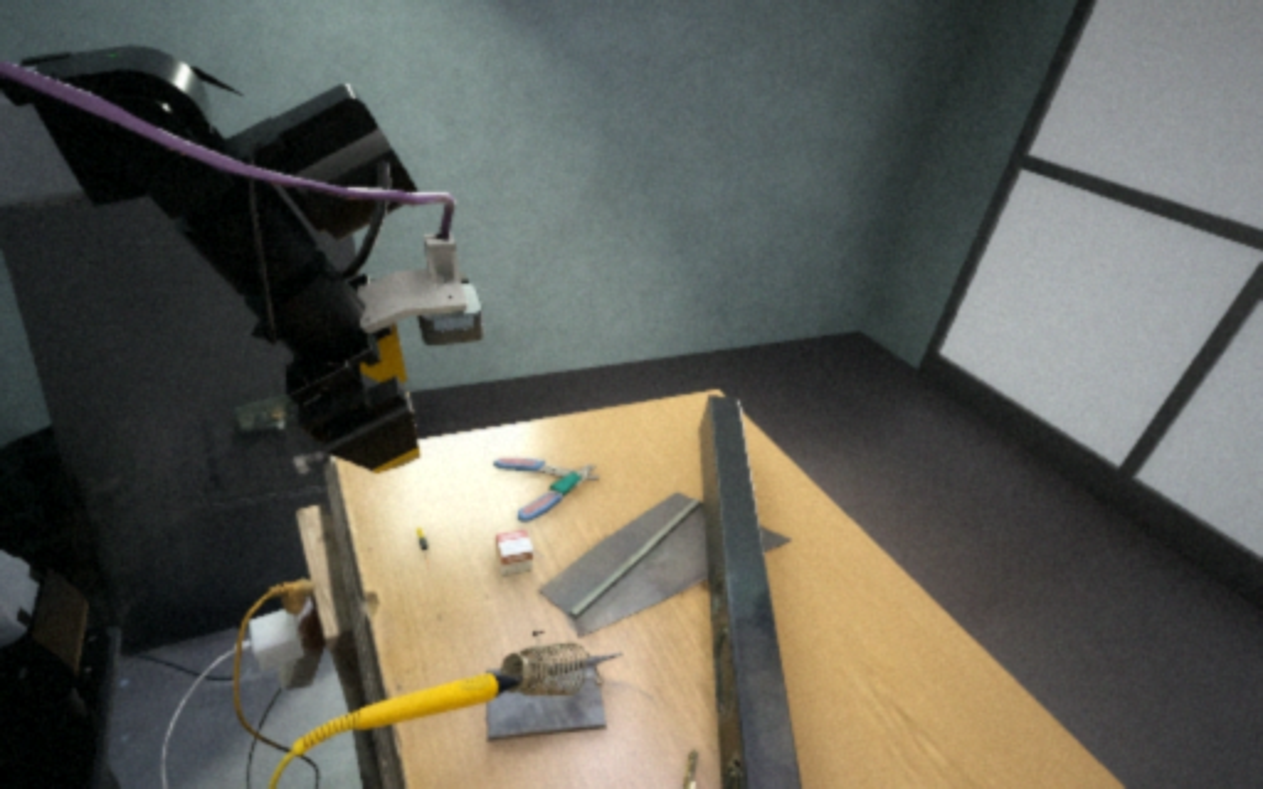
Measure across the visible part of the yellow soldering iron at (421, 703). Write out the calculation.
Actual span ≈ 13.4 cm
Edges: (360, 719), (522, 679)
Apparent span = √((522 − 360)² + (719 − 679)²) = 167 px
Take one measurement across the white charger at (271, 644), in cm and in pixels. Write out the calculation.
Actual span ≈ 5.9 cm
Edges: (262, 616), (278, 665)
Apparent span = √((278 − 262)² + (665 − 616)²) = 52 px
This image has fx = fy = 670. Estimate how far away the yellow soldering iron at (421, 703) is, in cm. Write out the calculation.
Distance from the camera = focal length × actual span / apparent span = 670 × 13.4 / 167 = 53.8 cm
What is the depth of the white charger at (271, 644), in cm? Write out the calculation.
Distance from the camera = focal length × actual span / apparent span = 670 × 5.9 / 52 = 76.0 cm
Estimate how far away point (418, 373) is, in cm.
241.9
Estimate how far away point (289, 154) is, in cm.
37.0
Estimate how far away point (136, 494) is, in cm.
140.3
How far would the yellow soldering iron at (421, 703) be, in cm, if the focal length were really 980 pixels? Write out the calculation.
Distance from the camera = focal length × actual span / apparent span = 980 × 13.4 / 167 = 78.6 cm
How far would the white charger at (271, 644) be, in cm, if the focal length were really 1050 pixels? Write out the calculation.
Distance from the camera = focal length × actual span / apparent span = 1050 × 5.9 / 52 = 119.1 cm
